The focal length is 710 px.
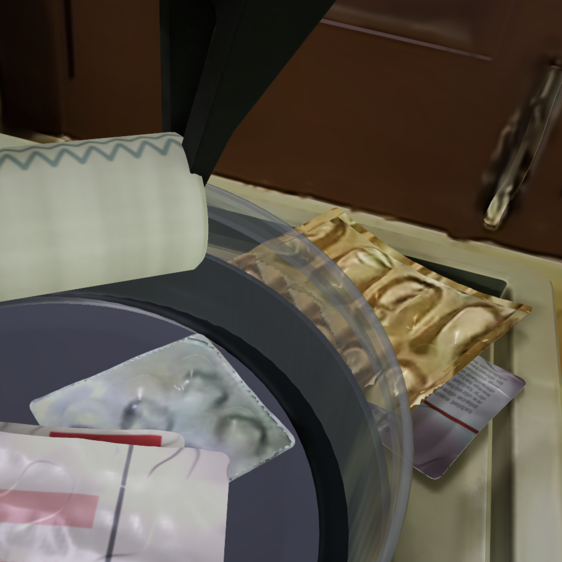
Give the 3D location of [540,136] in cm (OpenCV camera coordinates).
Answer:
(16.5, -9.2, 45.3)

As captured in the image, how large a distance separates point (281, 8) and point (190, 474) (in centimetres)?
11.6

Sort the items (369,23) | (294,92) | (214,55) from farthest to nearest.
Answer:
1. (294,92)
2. (369,23)
3. (214,55)

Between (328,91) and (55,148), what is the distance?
0.352m

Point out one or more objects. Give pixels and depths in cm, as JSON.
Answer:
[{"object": "clear round container", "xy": [333, 349], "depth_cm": 21.7}, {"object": "white bandage roll", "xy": [47, 205], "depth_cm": 16.2}, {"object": "grey disc", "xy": [322, 468], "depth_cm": 22.2}]

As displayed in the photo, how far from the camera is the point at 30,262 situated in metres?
0.163

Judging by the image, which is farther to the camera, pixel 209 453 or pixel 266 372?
pixel 266 372

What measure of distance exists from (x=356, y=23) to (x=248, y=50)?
1.124 feet

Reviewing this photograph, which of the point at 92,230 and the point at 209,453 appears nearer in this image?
the point at 92,230

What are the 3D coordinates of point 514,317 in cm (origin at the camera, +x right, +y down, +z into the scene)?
(8.9, 1.4, 27.1)

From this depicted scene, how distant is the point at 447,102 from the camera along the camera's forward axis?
48.0cm

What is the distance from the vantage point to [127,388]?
9.04 inches

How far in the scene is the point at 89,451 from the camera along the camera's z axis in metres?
0.186

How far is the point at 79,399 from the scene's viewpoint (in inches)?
8.96

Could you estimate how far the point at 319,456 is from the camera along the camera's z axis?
22.5cm

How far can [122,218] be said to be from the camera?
168 millimetres

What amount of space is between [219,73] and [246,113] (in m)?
0.014

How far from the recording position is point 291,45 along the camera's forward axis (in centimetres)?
14.6
